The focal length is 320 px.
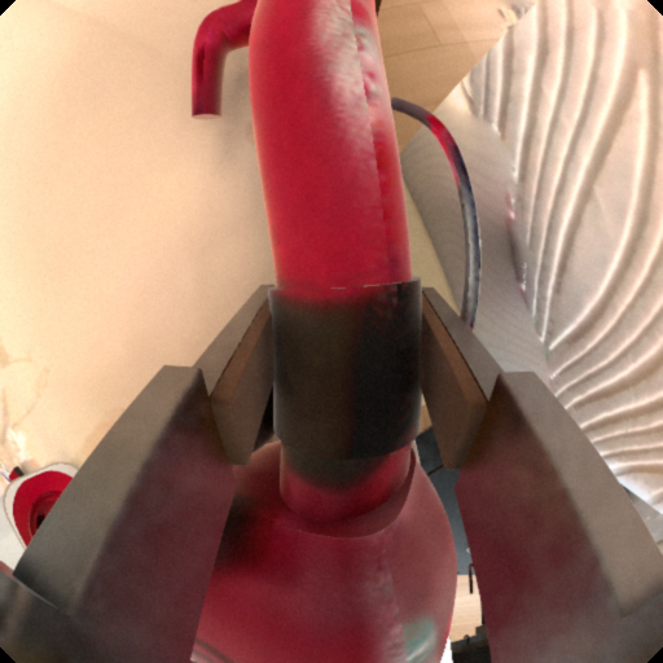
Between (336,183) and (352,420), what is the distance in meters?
0.044

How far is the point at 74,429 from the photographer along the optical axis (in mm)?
206

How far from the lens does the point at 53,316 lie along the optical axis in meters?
0.167

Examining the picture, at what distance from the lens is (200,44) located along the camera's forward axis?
62mm

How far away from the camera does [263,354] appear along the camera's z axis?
61 millimetres

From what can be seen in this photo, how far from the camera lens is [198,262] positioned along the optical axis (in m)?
0.126

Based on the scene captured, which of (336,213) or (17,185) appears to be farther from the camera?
(17,185)

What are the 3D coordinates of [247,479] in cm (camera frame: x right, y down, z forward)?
(-2.5, 4.4, 8.4)

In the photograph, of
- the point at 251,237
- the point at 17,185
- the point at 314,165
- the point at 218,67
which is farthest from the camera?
the point at 17,185

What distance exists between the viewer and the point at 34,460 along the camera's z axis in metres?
0.292

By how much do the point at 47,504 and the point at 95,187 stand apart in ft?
1.016

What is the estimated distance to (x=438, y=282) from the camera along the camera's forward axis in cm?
42.0

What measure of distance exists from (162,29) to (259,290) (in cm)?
16.2

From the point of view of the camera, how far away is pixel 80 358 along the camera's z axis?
170mm

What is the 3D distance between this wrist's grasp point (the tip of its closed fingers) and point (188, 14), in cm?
17.0

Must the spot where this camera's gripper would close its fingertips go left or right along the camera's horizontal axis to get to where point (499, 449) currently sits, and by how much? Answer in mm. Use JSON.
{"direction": "right", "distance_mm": 17}

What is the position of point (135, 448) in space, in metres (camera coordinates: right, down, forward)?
(-0.019, 0.012, 0.025)

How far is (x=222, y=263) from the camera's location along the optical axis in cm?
12.4

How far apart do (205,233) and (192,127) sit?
0.163ft

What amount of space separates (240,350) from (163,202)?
0.360 feet

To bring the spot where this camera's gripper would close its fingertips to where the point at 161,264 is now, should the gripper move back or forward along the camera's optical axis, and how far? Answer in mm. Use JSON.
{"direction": "forward", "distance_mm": 46}

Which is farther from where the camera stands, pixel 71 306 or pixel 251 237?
pixel 71 306

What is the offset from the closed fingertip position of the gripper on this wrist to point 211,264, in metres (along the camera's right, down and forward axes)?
(-0.055, -0.024, 0.040)

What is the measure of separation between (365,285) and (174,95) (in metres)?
0.136

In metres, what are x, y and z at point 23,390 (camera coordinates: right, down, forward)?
(-0.339, 0.065, 0.225)

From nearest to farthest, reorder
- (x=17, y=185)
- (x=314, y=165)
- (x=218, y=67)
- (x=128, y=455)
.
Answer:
(x=128, y=455) → (x=314, y=165) → (x=218, y=67) → (x=17, y=185)
